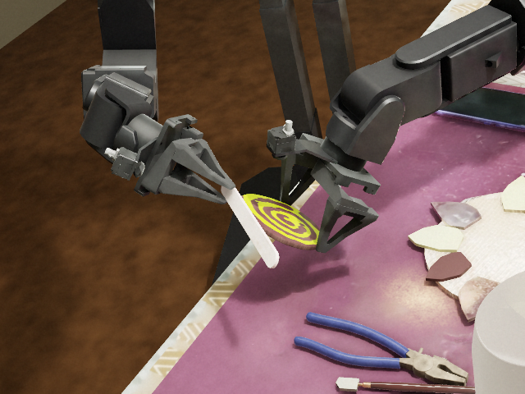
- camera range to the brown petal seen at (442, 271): 95.7cm.
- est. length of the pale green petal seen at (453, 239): 6.5cm.
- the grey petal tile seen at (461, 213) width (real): 5.3cm.
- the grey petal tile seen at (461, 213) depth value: 102.7cm.
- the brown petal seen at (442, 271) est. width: 5.1cm.
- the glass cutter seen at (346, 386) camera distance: 86.6cm.
